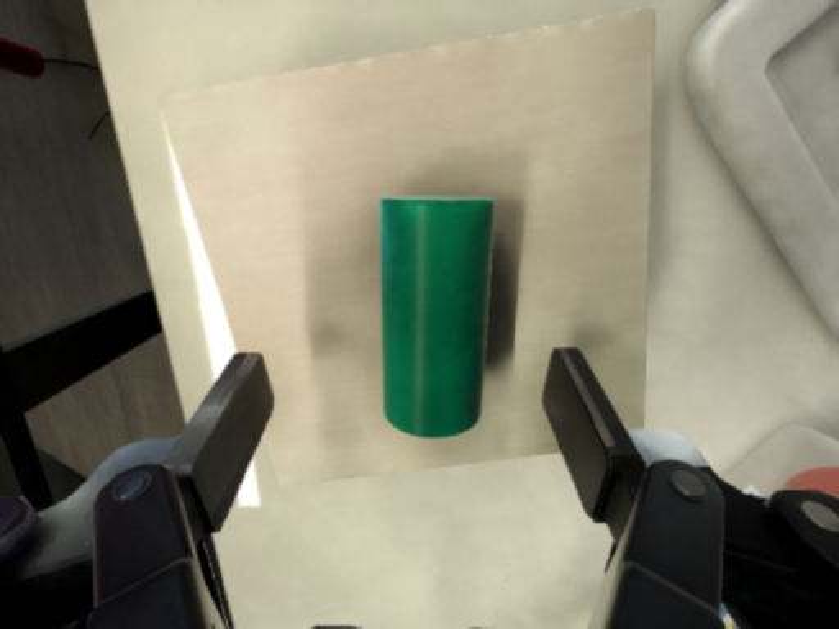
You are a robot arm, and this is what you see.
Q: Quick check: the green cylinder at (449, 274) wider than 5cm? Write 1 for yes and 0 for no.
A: 0
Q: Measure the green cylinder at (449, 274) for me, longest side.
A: That's around 6.1cm.
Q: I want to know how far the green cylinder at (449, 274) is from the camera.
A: Roughly 9.3cm from the viewpoint.
